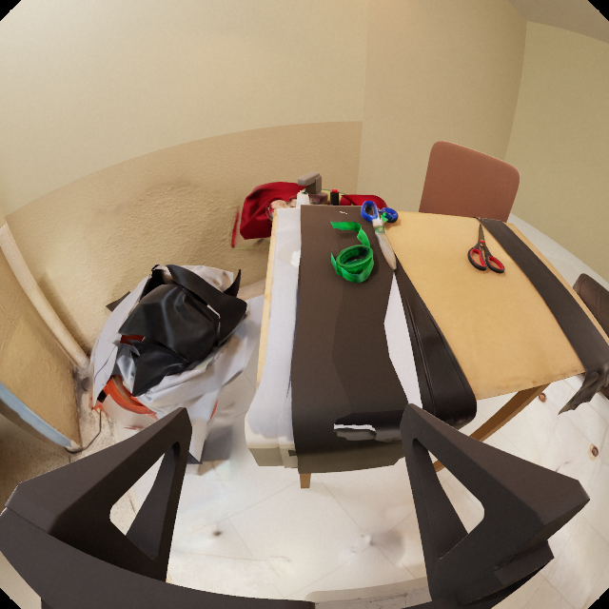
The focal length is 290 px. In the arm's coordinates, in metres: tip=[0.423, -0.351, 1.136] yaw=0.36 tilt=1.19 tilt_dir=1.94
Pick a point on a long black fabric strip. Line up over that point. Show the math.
Long black fabric strip: at (331, 314)
Spot straight below the gripper: (303, 523)
Gap right in the image ≈ 0.043 m
Gap up in the image ≈ 0.221 m
Image right, in the arm's axes = (cos(yaw), sin(yaw)) = (cos(0.36), sin(0.36)) = (0.936, 0.352)
Image up, in the arm's axes = (-sin(yaw), cos(yaw)) = (-0.352, 0.936)
Move = gap right × image right + gap up × image up = 0.043 × (0.936, 0.352) + 0.221 × (-0.352, 0.936) = (-0.038, 0.222) m
Target = tip + move = (0.423, -0.351) + (-0.038, 0.222) = (0.385, -0.129) m
Length of the move = √((-0.038)² + 0.222²) = 0.225 m
Lined up before the move (within 0.02 m)? 0.225 ≥ 0.02, so no
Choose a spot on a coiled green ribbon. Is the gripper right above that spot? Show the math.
Coiled green ribbon: at (348, 271)
Spot straight below the gripper: (303, 523)
Gap right in the image ≈ 0.074 m
Gap up in the image ≈ 0.302 m
Image right, in the arm's axes = (cos(yaw), sin(yaw)) = (cos(0.36), sin(0.36)) = (0.936, 0.352)
Image up, in the arm's axes = (-sin(yaw), cos(yaw)) = (-0.352, 0.936)
Move = gap right × image right + gap up × image up = 0.074 × (0.936, 0.352) + 0.302 × (-0.352, 0.936) = (-0.037, 0.309) m
Target = tip + move = (0.423, -0.351) + (-0.037, 0.309) = (0.386, -0.042) m
Length of the move = √((-0.037)² + 0.309²) = 0.311 m
Lined up (within 0.02 m)? 0.311 ≥ 0.02, so no
